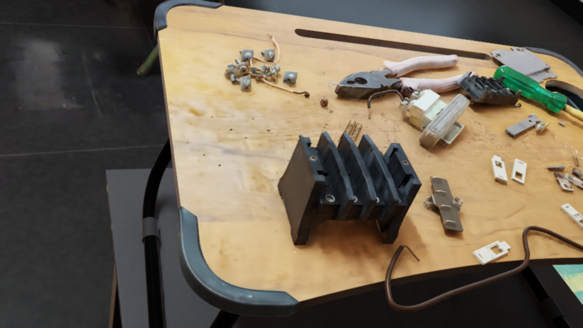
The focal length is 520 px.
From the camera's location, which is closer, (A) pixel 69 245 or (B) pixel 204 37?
(B) pixel 204 37

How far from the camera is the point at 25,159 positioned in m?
1.258

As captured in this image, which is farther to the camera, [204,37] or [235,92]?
[204,37]

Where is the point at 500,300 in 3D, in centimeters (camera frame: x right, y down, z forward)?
(31.0, 20.3, 77.5)

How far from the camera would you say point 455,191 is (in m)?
0.470

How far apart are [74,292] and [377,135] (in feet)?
2.636

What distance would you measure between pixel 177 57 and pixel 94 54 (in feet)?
4.154

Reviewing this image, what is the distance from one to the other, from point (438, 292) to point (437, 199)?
1.179 feet

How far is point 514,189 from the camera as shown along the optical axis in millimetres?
497

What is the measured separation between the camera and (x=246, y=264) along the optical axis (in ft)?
1.144

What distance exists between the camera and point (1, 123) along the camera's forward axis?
132.1 centimetres

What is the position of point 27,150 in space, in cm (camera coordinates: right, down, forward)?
(-64.7, -3.4, 128.2)

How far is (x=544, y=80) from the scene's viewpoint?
696 millimetres

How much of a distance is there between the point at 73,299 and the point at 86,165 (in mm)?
379

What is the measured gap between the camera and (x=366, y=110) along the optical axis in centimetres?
52.8

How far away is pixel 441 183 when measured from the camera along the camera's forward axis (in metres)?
0.459

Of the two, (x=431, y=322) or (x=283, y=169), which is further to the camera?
(x=431, y=322)
